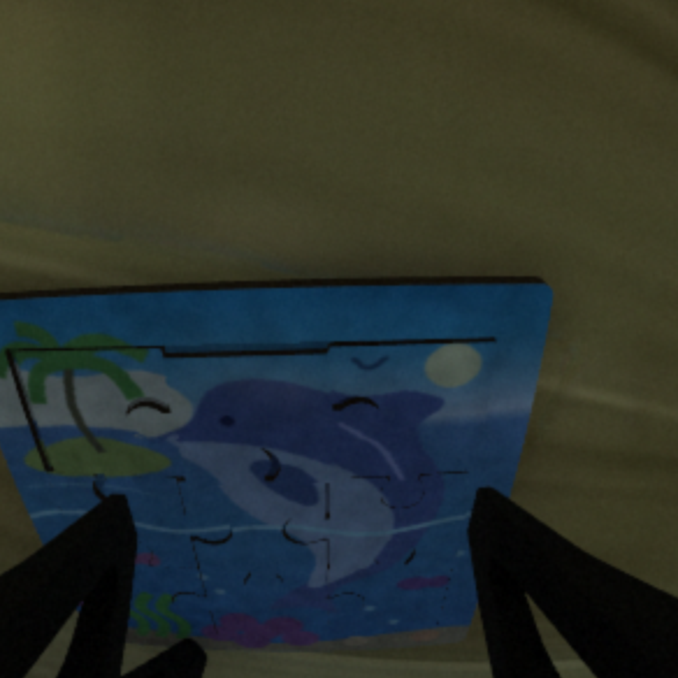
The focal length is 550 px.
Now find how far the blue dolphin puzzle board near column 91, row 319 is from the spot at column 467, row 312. Between the spot at column 467, row 312 and the blue dolphin puzzle board near column 91, row 319, the distance is 8.6 cm.
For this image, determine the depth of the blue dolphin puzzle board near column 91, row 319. The depth of the blue dolphin puzzle board near column 91, row 319 is 11.8 cm.
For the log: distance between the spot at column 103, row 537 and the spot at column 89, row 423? The straight-line distance between the spot at column 103, row 537 and the spot at column 89, row 423 is 5.1 cm.
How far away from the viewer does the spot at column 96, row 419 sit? The spot at column 96, row 419 lies at roughly 13.0 cm from the camera.
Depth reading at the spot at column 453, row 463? From the lens, the spot at column 453, row 463 is about 14.2 cm away.
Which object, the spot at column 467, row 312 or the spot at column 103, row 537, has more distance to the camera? Out of the spot at column 467, row 312 and the spot at column 103, row 537, the one further from the camera is the spot at column 467, row 312.
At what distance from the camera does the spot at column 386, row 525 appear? The spot at column 386, row 525 has a depth from the camera of 15.2 cm.
